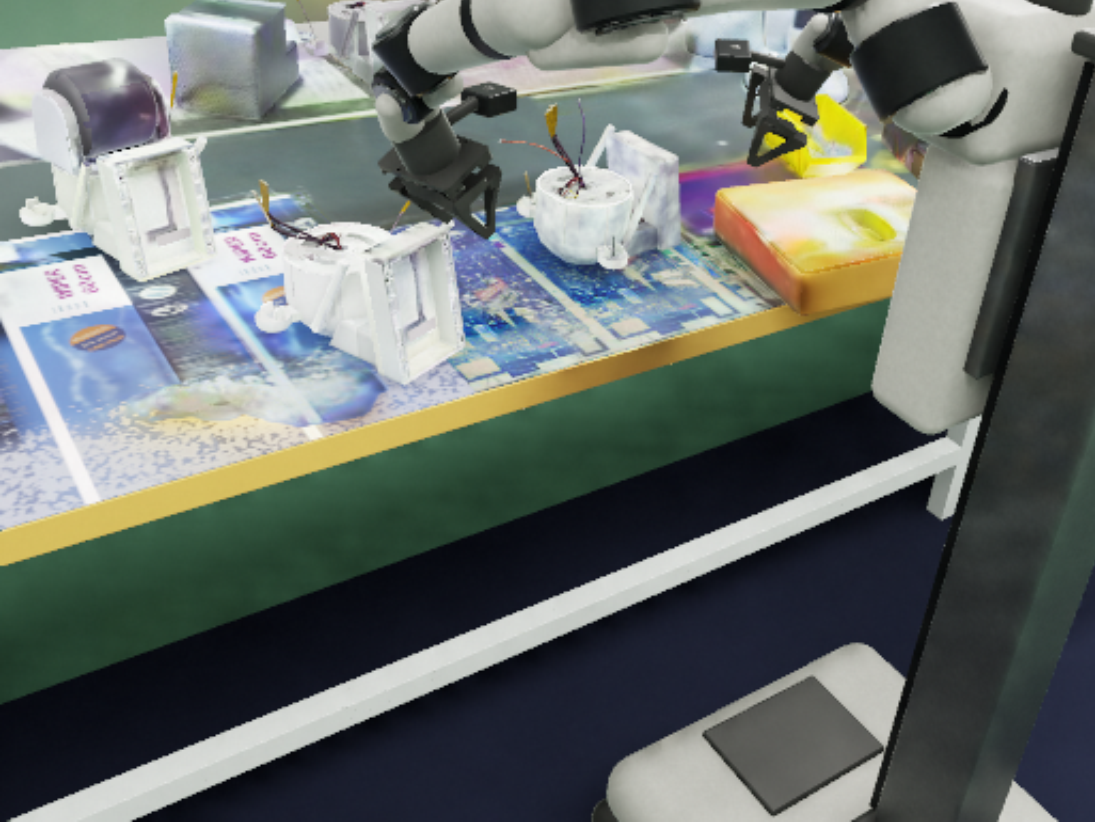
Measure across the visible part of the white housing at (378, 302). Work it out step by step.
Physical span ≈ 20.5 cm
Edge pixels: (260, 305), (458, 301)
Apparent span = √((458 - 260)² + (305 - 301)²) = 198 px
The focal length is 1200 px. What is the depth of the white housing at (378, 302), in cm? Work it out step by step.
Distance from the camera = focal length · physical span / apparent span = 1200 · 20.5 / 198 = 124.2 cm
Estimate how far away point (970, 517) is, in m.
1.181
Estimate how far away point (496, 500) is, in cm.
226.0
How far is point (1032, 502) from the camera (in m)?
1.112
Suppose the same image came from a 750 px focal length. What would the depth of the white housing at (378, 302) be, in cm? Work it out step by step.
Distance from the camera = focal length · physical span / apparent span = 750 · 20.5 / 198 = 77.7 cm
